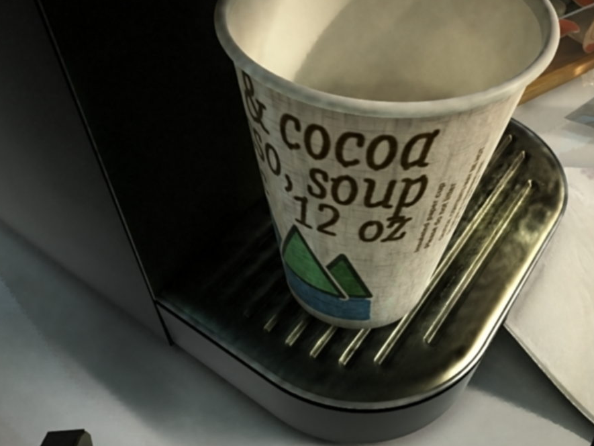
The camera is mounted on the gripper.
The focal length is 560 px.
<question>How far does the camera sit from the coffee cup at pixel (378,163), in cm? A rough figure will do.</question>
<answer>14 cm or so.</answer>
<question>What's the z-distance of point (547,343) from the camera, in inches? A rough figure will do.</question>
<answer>Point (547,343) sits about 9 in away.</answer>
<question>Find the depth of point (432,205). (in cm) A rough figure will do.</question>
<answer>Around 15 cm.</answer>
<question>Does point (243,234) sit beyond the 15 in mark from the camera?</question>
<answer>Nope</answer>
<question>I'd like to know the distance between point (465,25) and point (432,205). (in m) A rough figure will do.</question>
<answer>approx 0.06 m</answer>
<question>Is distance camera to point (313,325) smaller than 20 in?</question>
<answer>Yep</answer>
